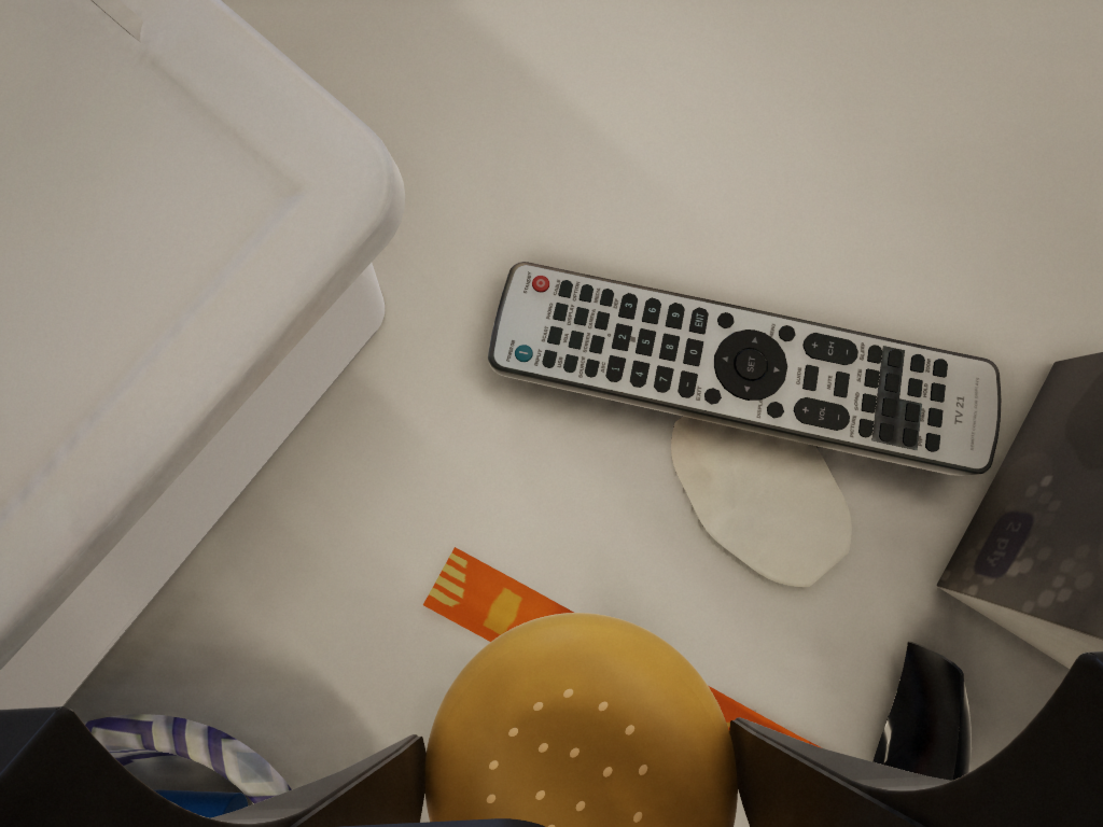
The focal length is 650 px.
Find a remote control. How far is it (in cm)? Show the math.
Location: (866, 390)
Edges: (495, 316), (999, 423)
Size in pixels = √((999 − 495)² + (423 − 316)²) = 515 px
Physical size ≈ 20.6 cm
Distance = focal length × physical size ÷ size in pixels = 650 × 20.6 ÷ 515 = 26.0 cm
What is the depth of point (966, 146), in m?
0.296
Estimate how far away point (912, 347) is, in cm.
26.5
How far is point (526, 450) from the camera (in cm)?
28.4
